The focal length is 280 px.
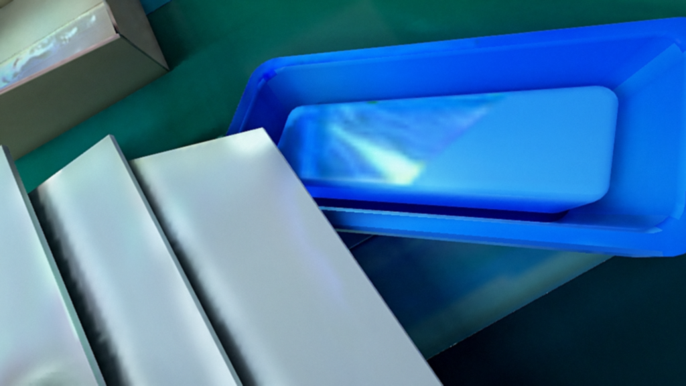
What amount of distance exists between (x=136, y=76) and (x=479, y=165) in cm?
28.3

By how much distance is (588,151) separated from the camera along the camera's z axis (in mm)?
143

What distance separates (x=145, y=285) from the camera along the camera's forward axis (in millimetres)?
138

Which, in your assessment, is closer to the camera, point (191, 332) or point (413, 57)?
point (191, 332)

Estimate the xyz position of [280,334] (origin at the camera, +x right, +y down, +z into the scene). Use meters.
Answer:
(-0.028, 0.063, 0.126)

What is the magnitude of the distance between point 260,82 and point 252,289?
118 millimetres

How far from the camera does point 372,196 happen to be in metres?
0.18

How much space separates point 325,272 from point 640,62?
19.9cm

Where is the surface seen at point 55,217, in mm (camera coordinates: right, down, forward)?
(-166, 14, 163)

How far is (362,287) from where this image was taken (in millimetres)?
122

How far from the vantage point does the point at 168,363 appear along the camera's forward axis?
0.419ft

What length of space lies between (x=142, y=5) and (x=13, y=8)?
0.15 meters

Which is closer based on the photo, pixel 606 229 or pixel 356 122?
pixel 606 229

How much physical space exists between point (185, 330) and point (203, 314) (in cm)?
1.1

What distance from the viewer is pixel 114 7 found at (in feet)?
0.69

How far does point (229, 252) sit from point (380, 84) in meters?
0.13

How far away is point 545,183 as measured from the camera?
0.14 meters

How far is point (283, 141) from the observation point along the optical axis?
6.84 inches

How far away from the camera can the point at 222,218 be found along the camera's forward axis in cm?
14.2

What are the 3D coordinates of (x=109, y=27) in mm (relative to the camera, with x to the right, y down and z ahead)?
(-230, -163, 277)

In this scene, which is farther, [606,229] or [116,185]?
[116,185]
